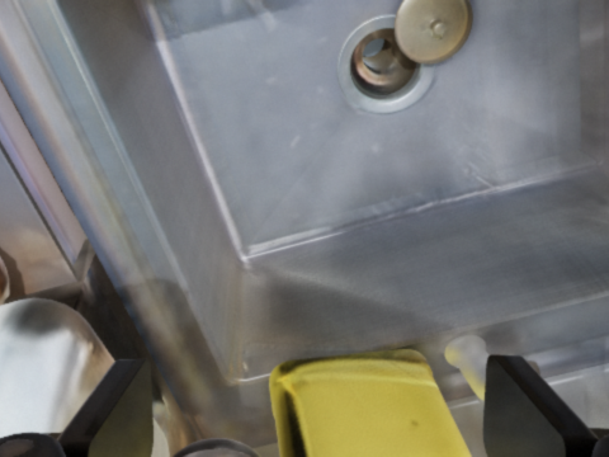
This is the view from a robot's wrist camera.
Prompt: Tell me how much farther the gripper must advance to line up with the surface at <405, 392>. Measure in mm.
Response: ~384 mm

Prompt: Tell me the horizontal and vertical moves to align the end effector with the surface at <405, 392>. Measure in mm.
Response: right: 92 mm, then down: 179 mm

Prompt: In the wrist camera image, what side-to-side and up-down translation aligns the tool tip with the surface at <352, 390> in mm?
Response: right: 44 mm, then down: 179 mm

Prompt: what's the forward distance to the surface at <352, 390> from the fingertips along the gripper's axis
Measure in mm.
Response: ~390 mm

